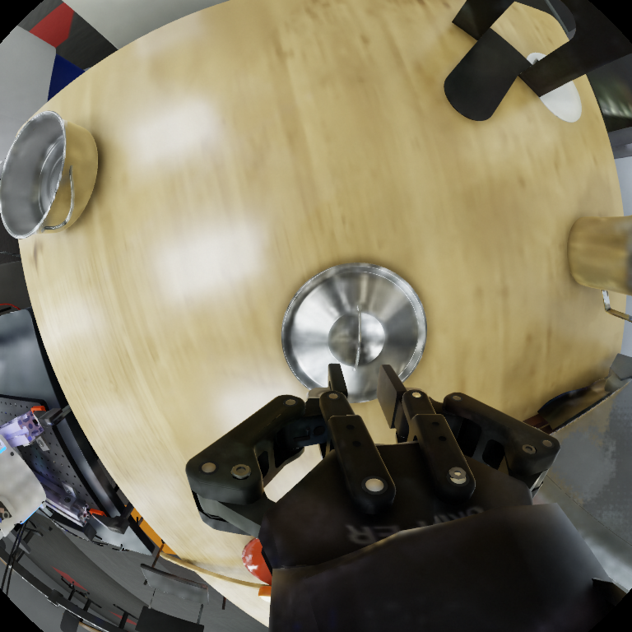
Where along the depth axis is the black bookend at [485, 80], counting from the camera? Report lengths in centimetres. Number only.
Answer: 17.1
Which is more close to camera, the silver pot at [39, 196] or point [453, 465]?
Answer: point [453, 465]
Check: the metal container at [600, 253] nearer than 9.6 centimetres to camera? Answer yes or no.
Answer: No.
